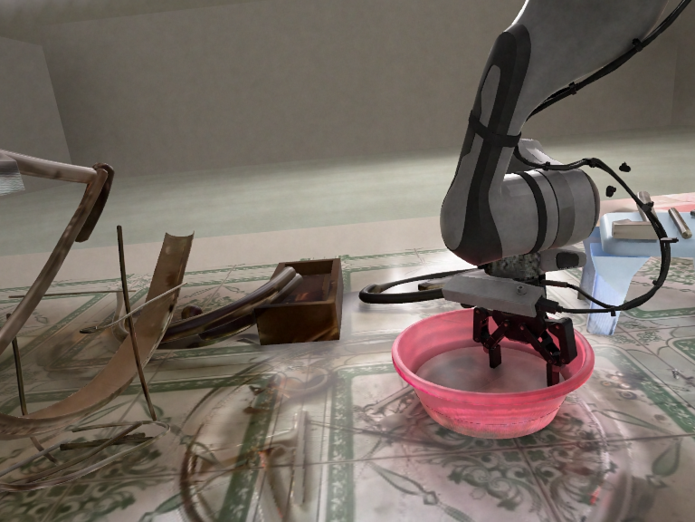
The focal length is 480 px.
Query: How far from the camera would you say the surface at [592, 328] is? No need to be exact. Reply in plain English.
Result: The camera is separated from the surface at [592, 328] by 89 centimetres.
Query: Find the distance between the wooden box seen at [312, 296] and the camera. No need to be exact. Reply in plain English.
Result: The z-distance from the camera to the wooden box seen at [312, 296] is 107 centimetres.
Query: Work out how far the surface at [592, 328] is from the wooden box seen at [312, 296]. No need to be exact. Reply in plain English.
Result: The straight-line distance between the surface at [592, 328] and the wooden box seen at [312, 296] is 56 centimetres.
